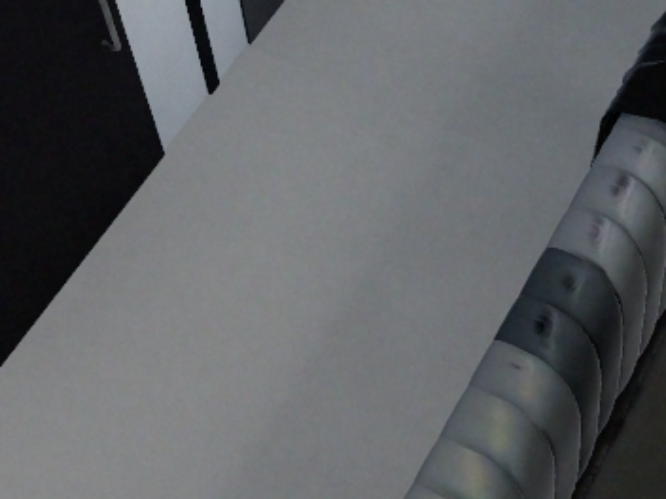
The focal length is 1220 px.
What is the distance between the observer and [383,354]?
3.109 m

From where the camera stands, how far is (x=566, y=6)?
3653 millimetres

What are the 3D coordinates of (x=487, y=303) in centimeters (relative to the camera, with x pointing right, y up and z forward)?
(39.5, -13.7, 316.3)

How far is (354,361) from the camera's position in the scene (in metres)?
3.104

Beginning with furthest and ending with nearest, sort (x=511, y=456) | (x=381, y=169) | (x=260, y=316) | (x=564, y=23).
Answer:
(x=564, y=23), (x=381, y=169), (x=260, y=316), (x=511, y=456)

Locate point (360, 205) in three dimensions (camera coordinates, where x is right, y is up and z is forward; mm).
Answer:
(75, 122, 3344)

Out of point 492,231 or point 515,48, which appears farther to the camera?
point 515,48

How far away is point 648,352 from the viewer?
2.576m

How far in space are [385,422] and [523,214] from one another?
700 millimetres

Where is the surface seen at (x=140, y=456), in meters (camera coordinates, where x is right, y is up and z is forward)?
(-0.473, -0.510, 3.013)

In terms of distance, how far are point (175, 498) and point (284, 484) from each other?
267mm

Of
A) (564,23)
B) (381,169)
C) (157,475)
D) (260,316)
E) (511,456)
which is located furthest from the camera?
(564,23)

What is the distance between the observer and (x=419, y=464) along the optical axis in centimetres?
295.5

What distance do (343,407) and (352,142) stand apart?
2.644 feet

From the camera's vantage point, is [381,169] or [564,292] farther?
[381,169]

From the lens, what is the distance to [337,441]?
299.8cm

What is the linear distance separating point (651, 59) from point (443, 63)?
134.4cm

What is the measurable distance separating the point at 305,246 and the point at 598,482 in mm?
1141

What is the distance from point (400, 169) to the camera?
3.395 meters

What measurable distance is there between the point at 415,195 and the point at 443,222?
0.115m

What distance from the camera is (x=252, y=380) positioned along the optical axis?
3097mm

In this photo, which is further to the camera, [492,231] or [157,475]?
[492,231]

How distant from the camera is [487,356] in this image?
2015mm
